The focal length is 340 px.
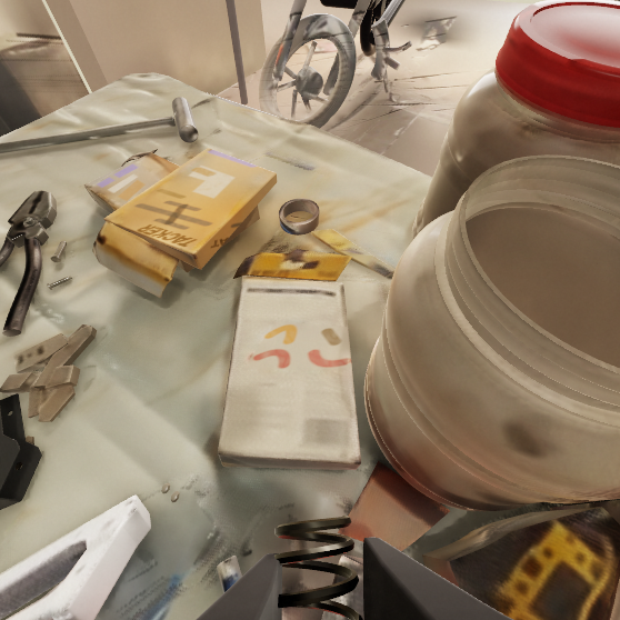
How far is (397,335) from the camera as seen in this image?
16.8 centimetres

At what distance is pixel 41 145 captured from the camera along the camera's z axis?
499 millimetres

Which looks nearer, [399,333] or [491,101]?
[399,333]

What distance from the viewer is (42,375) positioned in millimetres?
307

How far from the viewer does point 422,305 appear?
0.157 metres

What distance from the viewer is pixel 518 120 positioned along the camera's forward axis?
8.95 inches

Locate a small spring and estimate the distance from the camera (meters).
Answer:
(299, 530), 0.057 meters

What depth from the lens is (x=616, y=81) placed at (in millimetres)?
185

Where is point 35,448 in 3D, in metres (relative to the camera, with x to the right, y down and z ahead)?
(-0.222, 0.111, 0.278)

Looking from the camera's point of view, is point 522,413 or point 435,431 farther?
point 435,431

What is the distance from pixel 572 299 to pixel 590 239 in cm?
4.6

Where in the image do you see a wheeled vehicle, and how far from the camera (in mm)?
[273,66], 1578 mm

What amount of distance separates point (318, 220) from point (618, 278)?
0.287 m

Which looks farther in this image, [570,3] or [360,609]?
[570,3]

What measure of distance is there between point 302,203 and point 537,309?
27.7cm

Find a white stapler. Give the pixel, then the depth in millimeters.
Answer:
(103, 561), 214 millimeters

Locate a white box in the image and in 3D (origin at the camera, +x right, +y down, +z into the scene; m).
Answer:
[301, 388], at (-0.007, 0.063, 0.279)

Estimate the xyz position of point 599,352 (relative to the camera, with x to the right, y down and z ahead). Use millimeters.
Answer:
(186, 27, 221)

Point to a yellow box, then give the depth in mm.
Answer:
(226,183), 393 mm

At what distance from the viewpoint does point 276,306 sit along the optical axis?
1.063ft

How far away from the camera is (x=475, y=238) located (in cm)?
23.1

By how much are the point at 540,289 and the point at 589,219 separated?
77 mm
